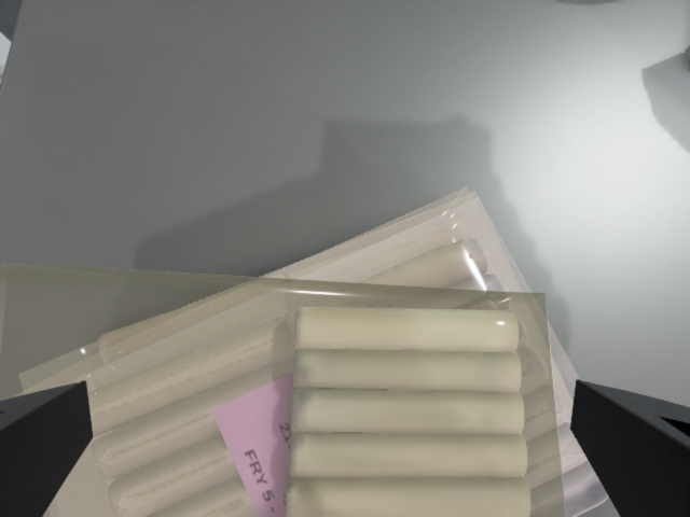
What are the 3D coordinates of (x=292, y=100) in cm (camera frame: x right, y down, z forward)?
(-2.4, -7.3, 29.9)

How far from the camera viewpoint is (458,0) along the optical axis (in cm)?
30.9

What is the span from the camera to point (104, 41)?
30.2cm

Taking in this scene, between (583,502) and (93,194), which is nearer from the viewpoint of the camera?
(583,502)

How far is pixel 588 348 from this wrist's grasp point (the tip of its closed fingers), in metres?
0.20

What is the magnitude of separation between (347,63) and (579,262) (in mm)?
139

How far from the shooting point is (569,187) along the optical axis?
0.30 metres

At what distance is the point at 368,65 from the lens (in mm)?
303

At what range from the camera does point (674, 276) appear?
0.953 feet

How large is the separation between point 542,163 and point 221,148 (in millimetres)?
146

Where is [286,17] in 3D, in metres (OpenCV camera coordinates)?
(-0.028, -0.113, 0.306)

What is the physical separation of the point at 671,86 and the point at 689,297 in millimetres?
99

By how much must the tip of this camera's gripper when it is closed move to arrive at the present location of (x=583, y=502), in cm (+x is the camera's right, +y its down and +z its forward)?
(8.3, 5.0, 10.1)

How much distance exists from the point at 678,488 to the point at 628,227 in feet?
0.74

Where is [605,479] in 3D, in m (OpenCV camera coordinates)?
(0.043, 0.037, 0.108)

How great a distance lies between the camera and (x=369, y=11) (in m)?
0.31

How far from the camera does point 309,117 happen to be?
29.8 centimetres

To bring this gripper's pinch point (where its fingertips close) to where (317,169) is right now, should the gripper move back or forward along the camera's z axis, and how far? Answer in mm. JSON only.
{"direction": "forward", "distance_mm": 174}

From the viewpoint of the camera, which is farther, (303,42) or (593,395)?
(303,42)

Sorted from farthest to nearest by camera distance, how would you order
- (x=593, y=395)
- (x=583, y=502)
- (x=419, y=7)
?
(x=419, y=7), (x=583, y=502), (x=593, y=395)

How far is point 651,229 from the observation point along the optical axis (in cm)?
29.4

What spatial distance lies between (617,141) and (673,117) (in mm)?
29

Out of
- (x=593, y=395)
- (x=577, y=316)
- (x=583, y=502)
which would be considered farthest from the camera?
(x=577, y=316)

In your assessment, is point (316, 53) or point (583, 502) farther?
point (316, 53)

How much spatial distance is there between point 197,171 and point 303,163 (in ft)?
0.16

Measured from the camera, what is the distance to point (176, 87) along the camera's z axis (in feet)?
0.98

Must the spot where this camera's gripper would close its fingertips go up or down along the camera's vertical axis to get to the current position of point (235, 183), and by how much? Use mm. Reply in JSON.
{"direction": "up", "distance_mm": 67}
